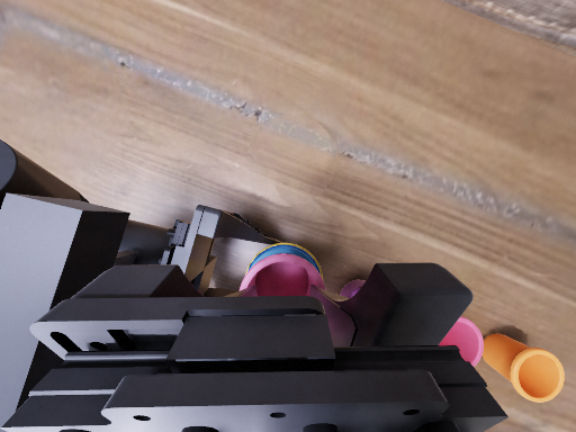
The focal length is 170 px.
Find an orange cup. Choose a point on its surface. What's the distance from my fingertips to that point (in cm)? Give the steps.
Where the fingertips would meet: at (284, 289), depth ~ 15.2 cm
Orange cup: at (515, 357), depth ~ 19.4 cm
Forward = object depth - fingertip depth = 19.4 - 15.2 = 4.2 cm
Right of the fingertips ~ 26.5 cm
Down from the fingertips ~ 9.7 cm
Distance = sqrt(forward**2 + right**2 + down**2) = sqrt(4.2**2 + 26.5**2 + 9.7**2) = 28.5 cm
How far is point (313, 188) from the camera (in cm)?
23.5
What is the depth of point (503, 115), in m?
0.24
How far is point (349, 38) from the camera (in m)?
0.24
